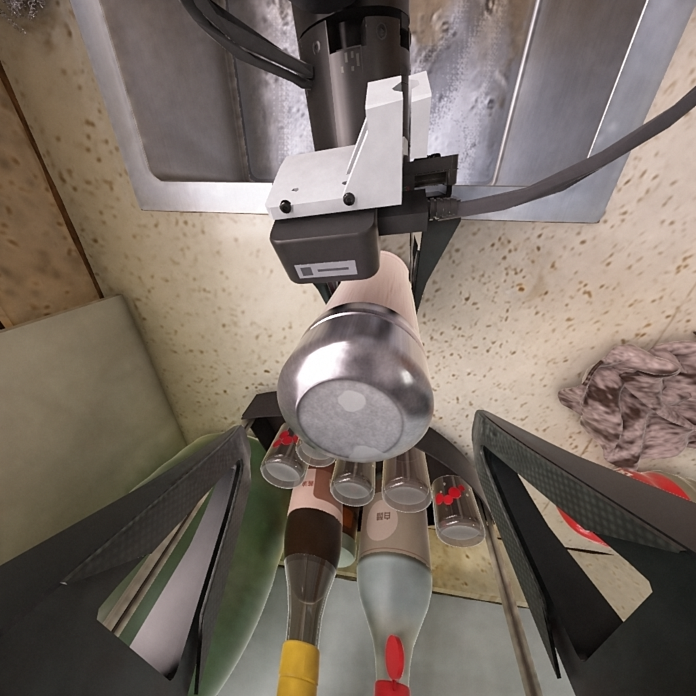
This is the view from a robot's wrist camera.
Of the two, the spot at pixel 604,184 and the small glass at pixel 453,510, the one nearest the camera is the spot at pixel 604,184.
Of the two, the grey brown cloth at pixel 624,412 and the spot at pixel 578,544, the one nearest the camera is the grey brown cloth at pixel 624,412.
Of the two, the spot at pixel 32,404 and the spot at pixel 278,29, the one nearest the camera is the spot at pixel 32,404.
Of the two, the spot at pixel 309,257 and the spot at pixel 618,389, the one nearest the camera is the spot at pixel 309,257.
